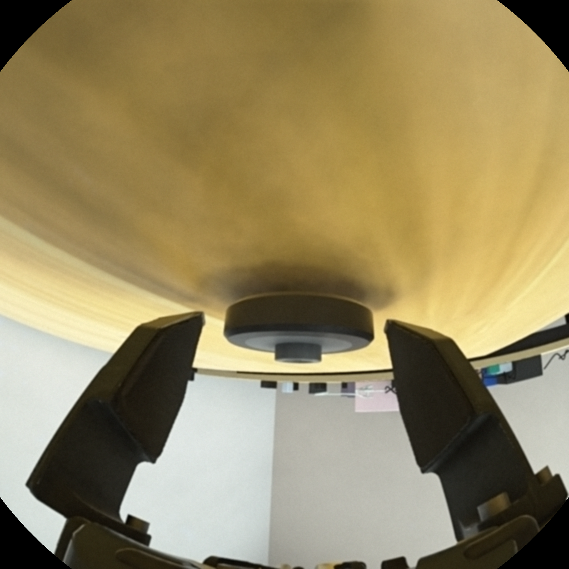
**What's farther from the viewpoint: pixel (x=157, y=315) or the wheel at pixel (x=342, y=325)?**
Pixel (x=157, y=315) sits farther back.

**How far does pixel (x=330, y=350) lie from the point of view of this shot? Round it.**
Estimated at 8 centimeters.

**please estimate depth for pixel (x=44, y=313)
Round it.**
18 centimeters, roughly.

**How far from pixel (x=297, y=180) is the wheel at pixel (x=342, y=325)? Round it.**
Best guess: 4 centimeters.

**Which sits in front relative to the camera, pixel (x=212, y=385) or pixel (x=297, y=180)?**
That would be pixel (x=297, y=180).

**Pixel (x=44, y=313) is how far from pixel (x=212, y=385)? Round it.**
119 centimeters or so.

